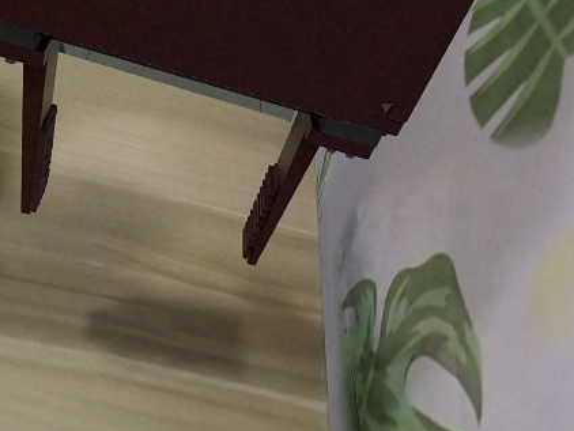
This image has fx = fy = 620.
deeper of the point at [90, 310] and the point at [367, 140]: the point at [90, 310]
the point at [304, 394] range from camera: 33.7 cm
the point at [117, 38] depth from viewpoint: 20.5 cm
